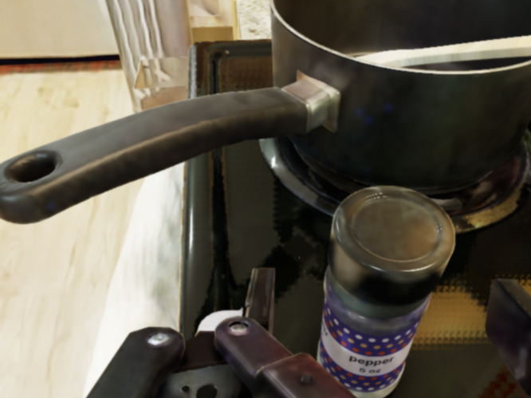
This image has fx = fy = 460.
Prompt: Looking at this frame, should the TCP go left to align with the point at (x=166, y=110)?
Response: yep

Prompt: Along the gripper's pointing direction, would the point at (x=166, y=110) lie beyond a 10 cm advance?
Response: nope

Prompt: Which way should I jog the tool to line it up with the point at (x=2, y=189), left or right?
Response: left

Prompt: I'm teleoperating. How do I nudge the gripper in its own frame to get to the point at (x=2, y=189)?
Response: 13.9 cm to the left / 3.5 cm up / 1.3 cm forward

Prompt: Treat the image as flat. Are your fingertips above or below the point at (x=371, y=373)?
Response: above

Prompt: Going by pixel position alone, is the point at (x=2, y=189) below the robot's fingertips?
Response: nope

